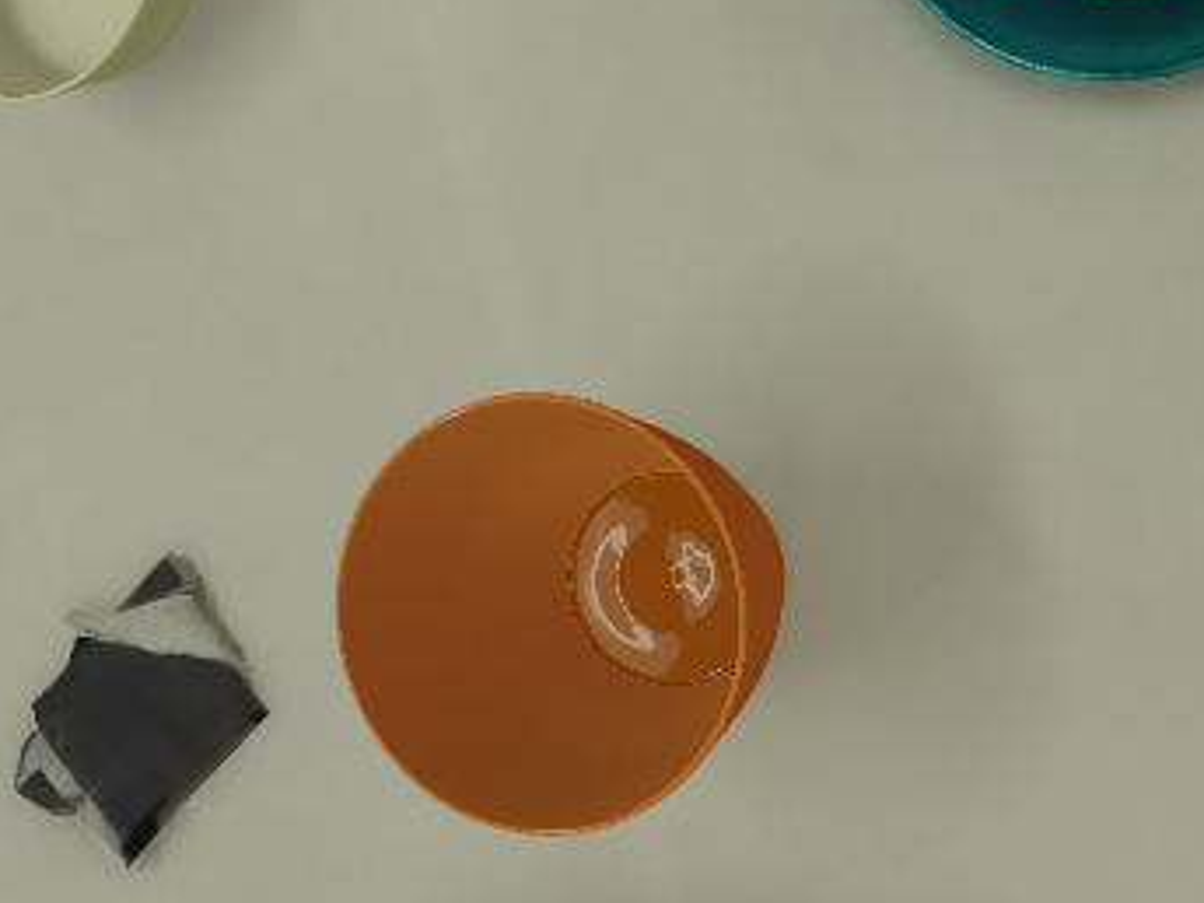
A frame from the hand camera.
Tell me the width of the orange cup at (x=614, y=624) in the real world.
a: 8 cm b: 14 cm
a: 8 cm
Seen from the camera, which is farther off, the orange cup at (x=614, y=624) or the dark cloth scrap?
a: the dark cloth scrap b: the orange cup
a: the dark cloth scrap
